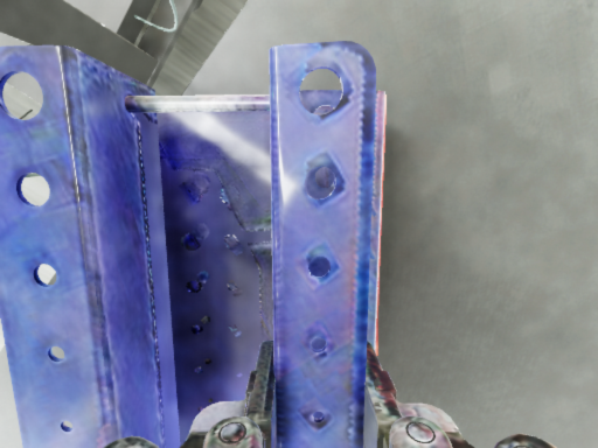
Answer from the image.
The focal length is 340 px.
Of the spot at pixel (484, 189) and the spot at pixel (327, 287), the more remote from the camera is the spot at pixel (484, 189).
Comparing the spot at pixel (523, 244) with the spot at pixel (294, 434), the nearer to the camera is the spot at pixel (294, 434).
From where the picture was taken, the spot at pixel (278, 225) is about 84 millimeters away.
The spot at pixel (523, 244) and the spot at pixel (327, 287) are 148 millimeters apart.
